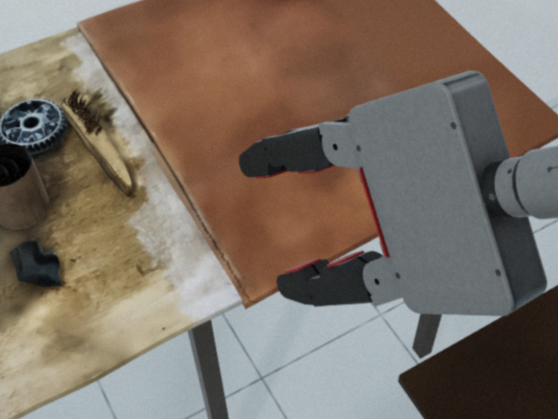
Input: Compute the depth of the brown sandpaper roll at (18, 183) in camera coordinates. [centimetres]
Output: 104.1
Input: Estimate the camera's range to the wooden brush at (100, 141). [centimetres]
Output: 117.4
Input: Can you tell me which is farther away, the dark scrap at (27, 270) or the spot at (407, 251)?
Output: dark scrap at (27, 270)
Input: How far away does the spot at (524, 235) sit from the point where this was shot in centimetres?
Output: 57.5
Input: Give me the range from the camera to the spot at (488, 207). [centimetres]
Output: 55.3
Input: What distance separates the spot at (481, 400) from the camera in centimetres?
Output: 145.2
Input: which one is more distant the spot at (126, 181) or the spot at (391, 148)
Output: spot at (126, 181)
